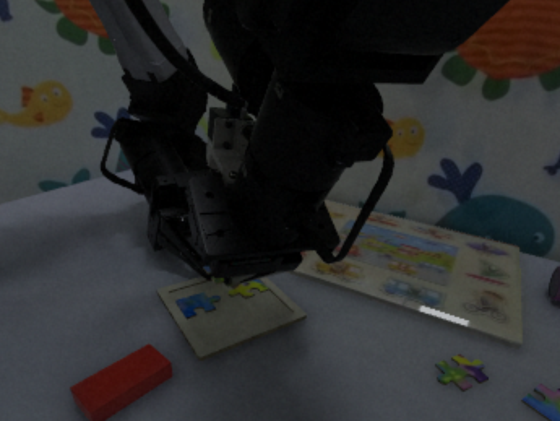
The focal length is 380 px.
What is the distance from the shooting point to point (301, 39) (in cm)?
14.3

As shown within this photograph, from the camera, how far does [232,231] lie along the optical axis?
247 mm

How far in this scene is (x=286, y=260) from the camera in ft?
0.888

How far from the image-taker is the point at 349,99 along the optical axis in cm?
17.9

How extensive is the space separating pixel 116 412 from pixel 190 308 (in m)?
0.116

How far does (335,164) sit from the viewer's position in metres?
0.187

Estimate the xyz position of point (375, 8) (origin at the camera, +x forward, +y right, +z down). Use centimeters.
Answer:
(13.0, 3.1, -6.3)

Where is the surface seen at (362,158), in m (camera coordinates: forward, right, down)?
(0.182, 0.039, -0.023)

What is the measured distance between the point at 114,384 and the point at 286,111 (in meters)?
0.212

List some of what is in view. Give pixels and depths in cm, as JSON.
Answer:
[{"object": "wooden puzzle tray", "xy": [213, 332], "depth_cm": 31.9}, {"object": "red block", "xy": [127, 376], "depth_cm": 25.5}]

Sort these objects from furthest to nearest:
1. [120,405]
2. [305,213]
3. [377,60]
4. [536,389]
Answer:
[536,389]
[120,405]
[305,213]
[377,60]

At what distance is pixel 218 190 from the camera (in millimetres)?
264

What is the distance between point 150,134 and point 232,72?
26.1cm

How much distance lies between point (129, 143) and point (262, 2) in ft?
1.127

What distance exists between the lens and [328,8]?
0.450ft

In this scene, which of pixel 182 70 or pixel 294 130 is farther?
pixel 182 70

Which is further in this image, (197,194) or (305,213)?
(197,194)

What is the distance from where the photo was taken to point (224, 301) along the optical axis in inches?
14.22
